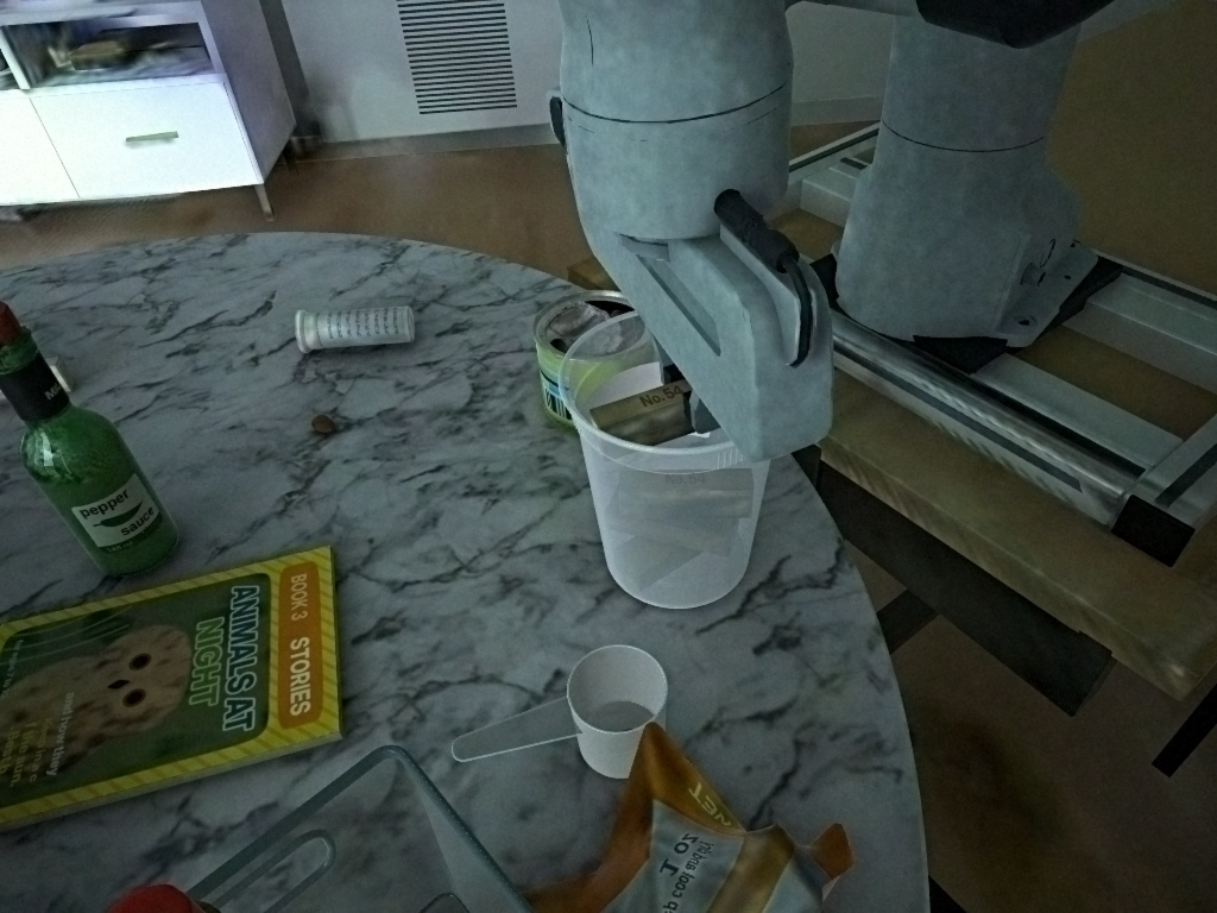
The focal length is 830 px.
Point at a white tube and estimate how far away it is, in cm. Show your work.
Position in the image: (386, 323)
Edges: (318, 330), (414, 323)
Size in pixels = √((414 - 318)² + (330 - 323)²) = 96 px
Physical size ≈ 7.4 cm
Distance = focal length · physical size / size in pixels = 830 · 7.4 / 96 = 64.0 cm
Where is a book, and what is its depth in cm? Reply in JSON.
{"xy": [64, 747], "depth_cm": 41.8}
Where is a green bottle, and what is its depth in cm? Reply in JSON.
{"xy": [138, 518], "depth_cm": 48.9}
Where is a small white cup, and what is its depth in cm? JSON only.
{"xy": [624, 685], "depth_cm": 42.2}
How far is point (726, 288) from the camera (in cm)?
29.5
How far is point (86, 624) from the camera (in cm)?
47.4
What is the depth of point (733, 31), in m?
0.274
